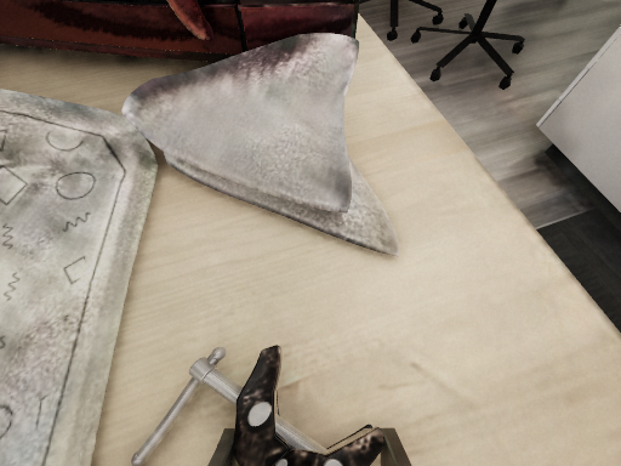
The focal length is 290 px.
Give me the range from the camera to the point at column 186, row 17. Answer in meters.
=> 0.225 meters
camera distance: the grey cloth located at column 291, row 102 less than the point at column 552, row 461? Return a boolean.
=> False
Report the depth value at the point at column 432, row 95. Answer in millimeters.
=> 1610 millimeters
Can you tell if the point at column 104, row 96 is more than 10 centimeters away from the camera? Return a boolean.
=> True
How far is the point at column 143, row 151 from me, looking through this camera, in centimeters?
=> 24.7 centimeters
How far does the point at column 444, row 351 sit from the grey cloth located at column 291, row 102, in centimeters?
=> 21.0 centimeters
